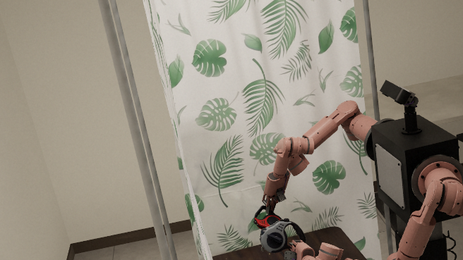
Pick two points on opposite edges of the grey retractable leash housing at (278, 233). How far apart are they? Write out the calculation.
Physical span ≈ 9.7 cm
Endpoints: (274, 222), (285, 248)
Span in the image = √((285 − 274)² + (248 − 222)²) = 28 px
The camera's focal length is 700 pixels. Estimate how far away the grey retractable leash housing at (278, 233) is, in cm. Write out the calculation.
Distance = focal length × physical span / span in the image = 700 × 9.7 / 28 = 242.5 cm
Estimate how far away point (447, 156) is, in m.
2.150
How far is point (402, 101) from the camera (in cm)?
221.8
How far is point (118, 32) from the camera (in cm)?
266.3
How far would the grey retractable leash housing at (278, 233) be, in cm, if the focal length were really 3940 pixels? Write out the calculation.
Distance = focal length × physical span / span in the image = 3940 × 9.7 / 28 = 1364.9 cm
